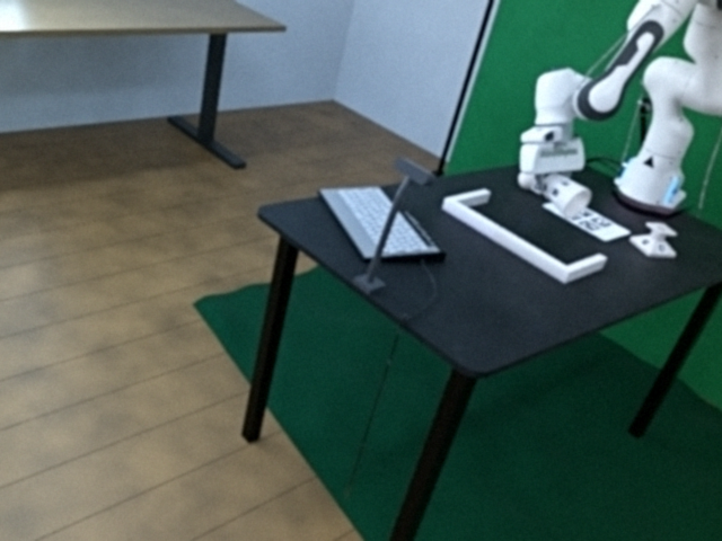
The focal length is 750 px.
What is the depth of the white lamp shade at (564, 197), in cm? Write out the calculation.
Actual size ≈ 10.6 cm
Opposite edges: (547, 188), (584, 207)
Size in the image = sqrt((584 - 547)^2 + (207 - 188)^2) = 42 px
Depth = focal length * actual size / size in the image = 750 * 10.6 / 42 = 189.3 cm
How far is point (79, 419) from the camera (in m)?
2.114
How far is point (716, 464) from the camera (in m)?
2.431
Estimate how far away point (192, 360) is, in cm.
242.7
